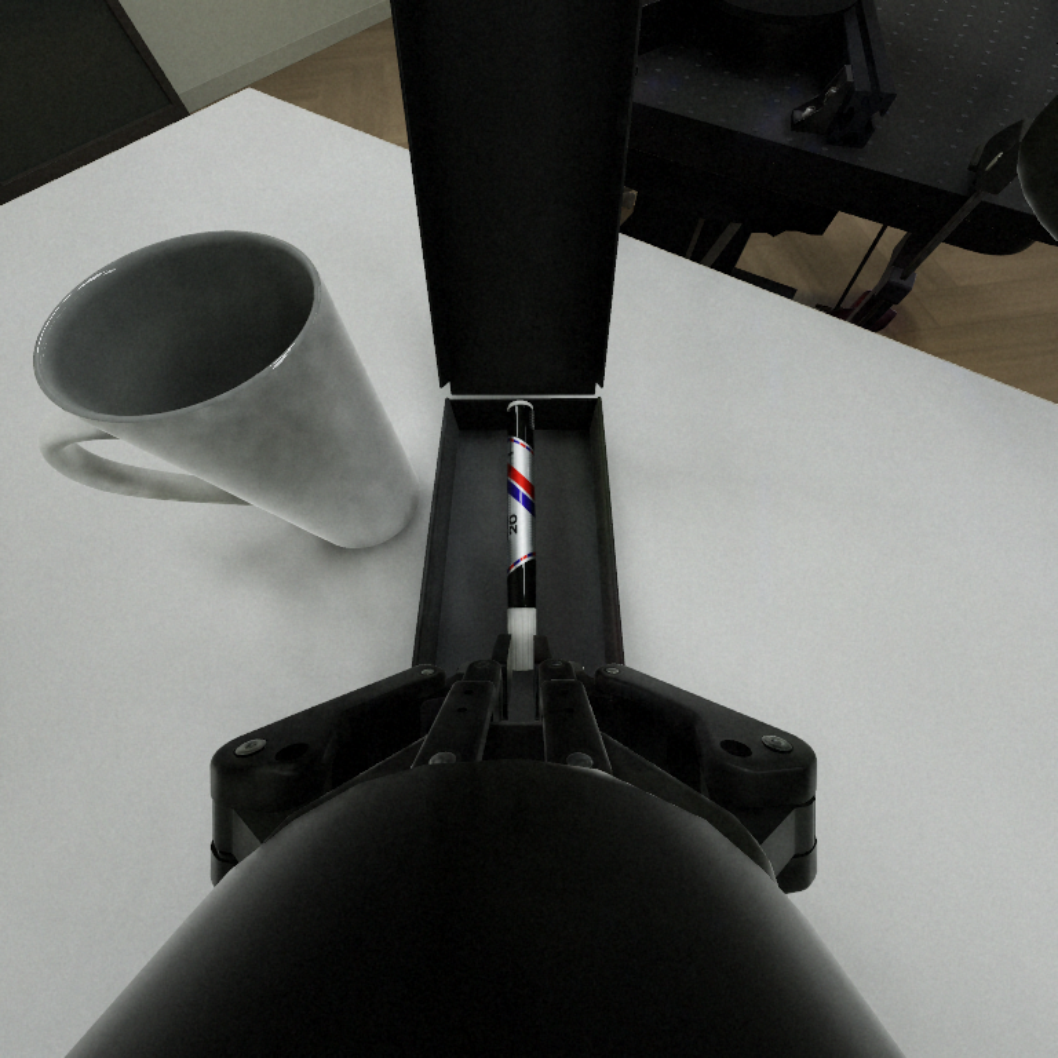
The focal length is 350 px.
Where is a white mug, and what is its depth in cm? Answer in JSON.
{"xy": [200, 325], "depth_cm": 14.0}
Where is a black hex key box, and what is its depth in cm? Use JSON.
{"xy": [544, 79], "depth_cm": 14.5}
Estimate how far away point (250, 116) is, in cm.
41.6
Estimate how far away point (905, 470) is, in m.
0.23
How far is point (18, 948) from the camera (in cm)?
14.8
